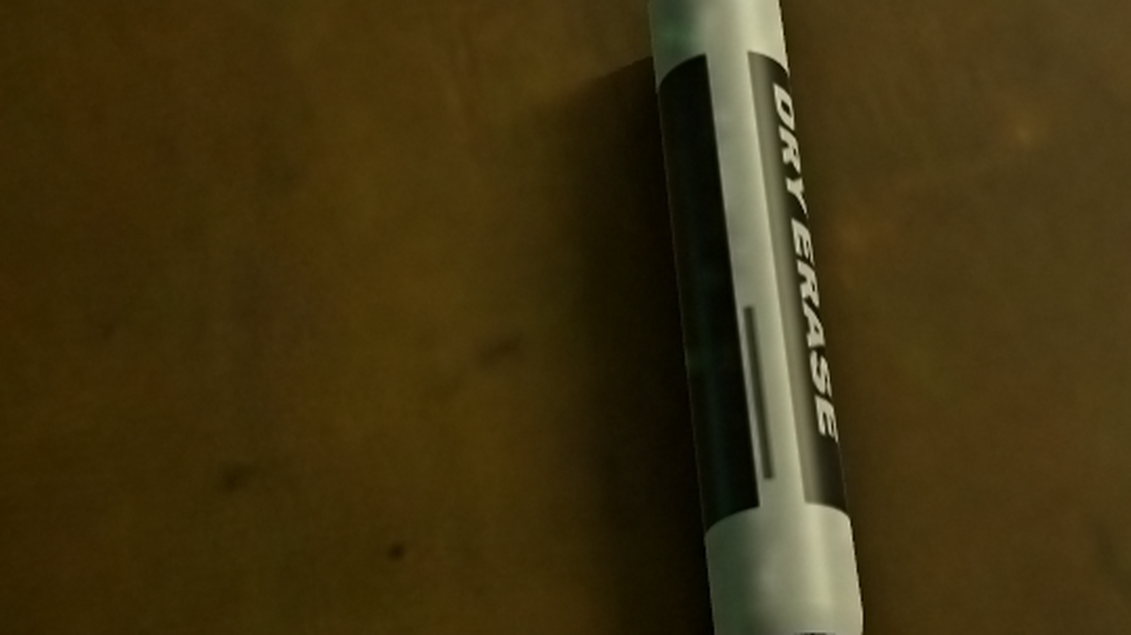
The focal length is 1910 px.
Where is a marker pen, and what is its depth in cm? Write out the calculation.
Position in the image: (742, 382)
Edge pixels: (681, 318), (818, 300)
Size in pixels = sqrt((818 - 681)**2 + (318 - 300)**2) = 138 px
Real size ~ 1.7 cm
Distance from the camera = focal length * real size / size in pixels = 1910 * 1.7 / 138 = 23.5 cm
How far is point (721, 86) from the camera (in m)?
0.236
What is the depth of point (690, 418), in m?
0.239
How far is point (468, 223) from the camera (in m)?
0.249
